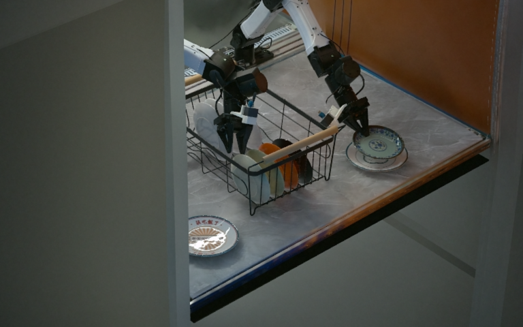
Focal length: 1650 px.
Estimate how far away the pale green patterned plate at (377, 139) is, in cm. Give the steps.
Actual span ≈ 15.0 cm
Edge pixels: (352, 142), (403, 142)
Apparent span = 403 − 352 = 51 px
Distance = focal length × actual span / apparent span = 1650 × 15.0 / 51 = 485.3 cm
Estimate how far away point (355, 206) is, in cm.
457.3
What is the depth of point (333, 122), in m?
4.718
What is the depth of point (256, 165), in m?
4.456
